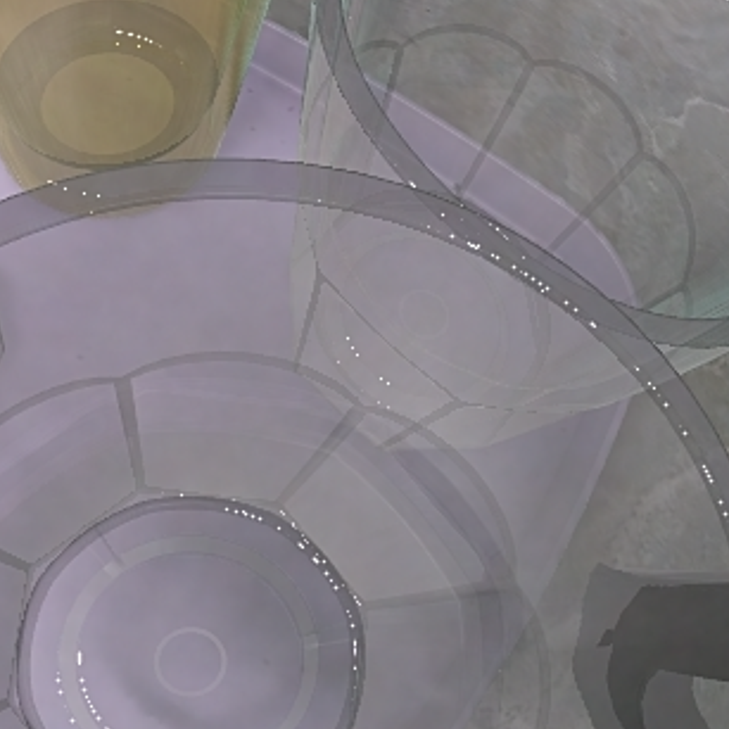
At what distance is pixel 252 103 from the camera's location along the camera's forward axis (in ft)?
0.601

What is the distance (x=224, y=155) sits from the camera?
6.91 inches

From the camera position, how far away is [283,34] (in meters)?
0.179

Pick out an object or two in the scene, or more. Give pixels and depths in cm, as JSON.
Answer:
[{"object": "clear container", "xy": [98, 656], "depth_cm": 11.0}]

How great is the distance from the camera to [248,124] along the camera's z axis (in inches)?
7.11
